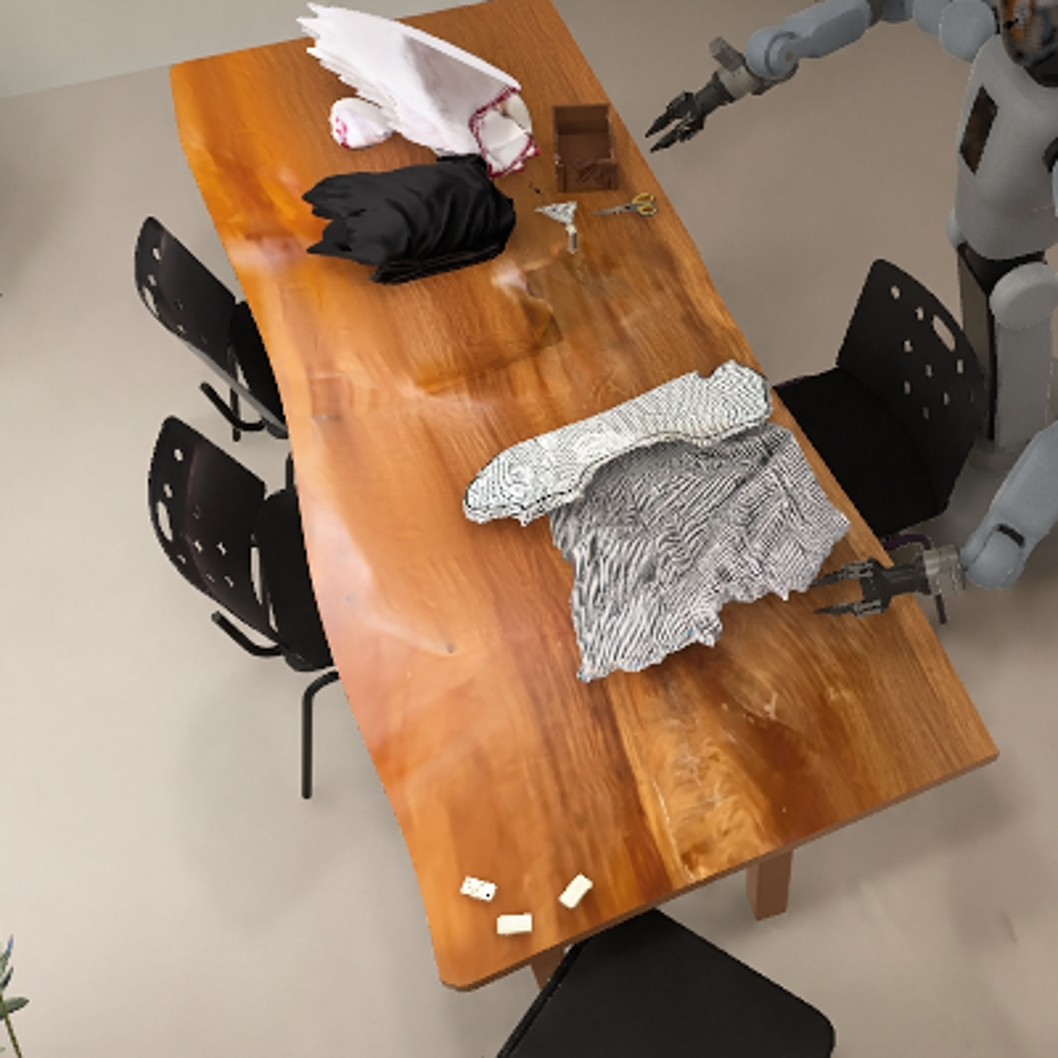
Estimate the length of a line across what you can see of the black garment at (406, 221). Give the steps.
Real size ≈ 39.1 cm
Edge pixels: (322, 237), (513, 203)
Apparent size = √((513 - 322)² + (237 - 203)²) = 194 px
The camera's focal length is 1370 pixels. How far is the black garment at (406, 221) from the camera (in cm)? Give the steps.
Distance from the camera = focal length · real size / apparent size = 1370 · 39.1 / 194 = 276.1 cm
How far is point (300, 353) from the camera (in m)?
2.73
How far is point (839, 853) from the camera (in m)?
2.92
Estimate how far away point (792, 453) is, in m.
2.54
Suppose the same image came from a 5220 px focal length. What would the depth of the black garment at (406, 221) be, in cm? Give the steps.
Distance from the camera = focal length · real size / apparent size = 5220 · 39.1 / 194 = 1052.1 cm
